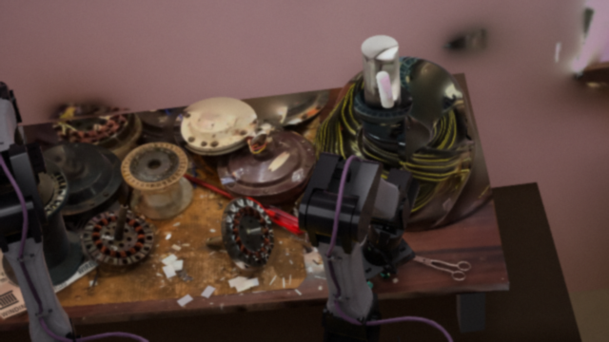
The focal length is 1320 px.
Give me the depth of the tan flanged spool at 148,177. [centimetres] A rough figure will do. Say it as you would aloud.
two hundred forty-seven centimetres
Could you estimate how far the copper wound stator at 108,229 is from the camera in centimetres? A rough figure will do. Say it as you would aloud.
two hundred forty-five centimetres
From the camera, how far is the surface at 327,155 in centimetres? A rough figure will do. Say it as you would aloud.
one hundred ninety-three centimetres
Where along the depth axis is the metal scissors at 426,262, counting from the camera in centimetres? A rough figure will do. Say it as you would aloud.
two hundred thirty-six centimetres
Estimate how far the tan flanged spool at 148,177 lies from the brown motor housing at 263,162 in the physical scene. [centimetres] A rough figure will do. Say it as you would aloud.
twenty-two centimetres
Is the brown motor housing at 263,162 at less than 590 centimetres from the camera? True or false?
true
